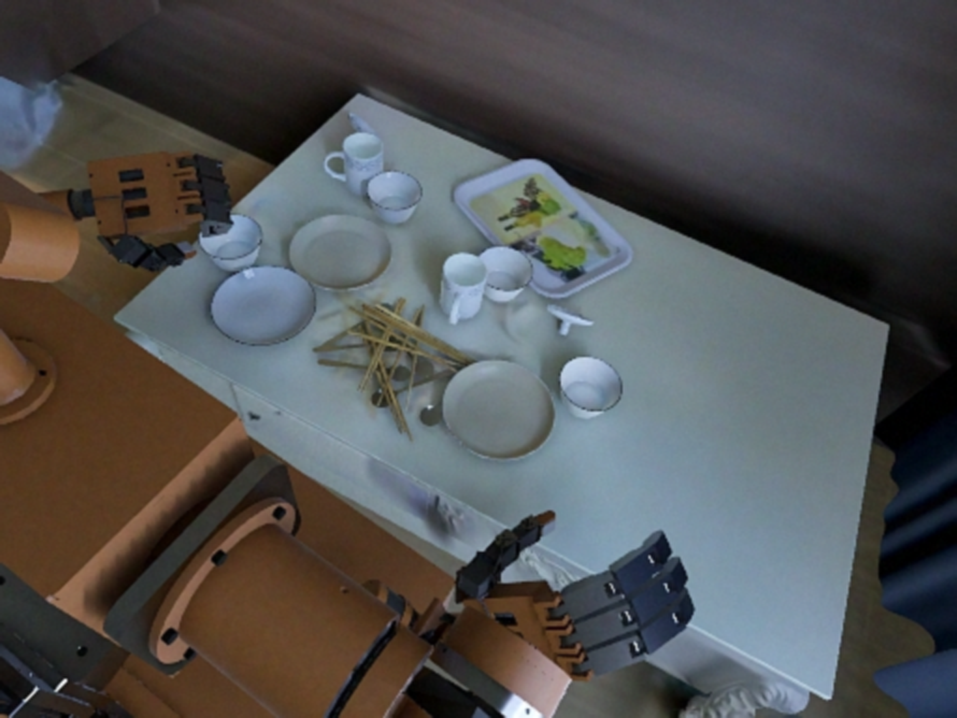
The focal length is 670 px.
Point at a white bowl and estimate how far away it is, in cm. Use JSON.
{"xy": [404, 195], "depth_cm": 140.8}
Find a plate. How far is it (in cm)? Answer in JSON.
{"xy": [486, 408], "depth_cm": 115.7}
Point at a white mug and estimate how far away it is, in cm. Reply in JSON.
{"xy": [369, 163], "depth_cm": 133.9}
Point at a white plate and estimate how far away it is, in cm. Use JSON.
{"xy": [285, 303], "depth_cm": 122.6}
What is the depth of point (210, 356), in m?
1.15
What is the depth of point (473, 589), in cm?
84.2
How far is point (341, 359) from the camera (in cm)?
118.0
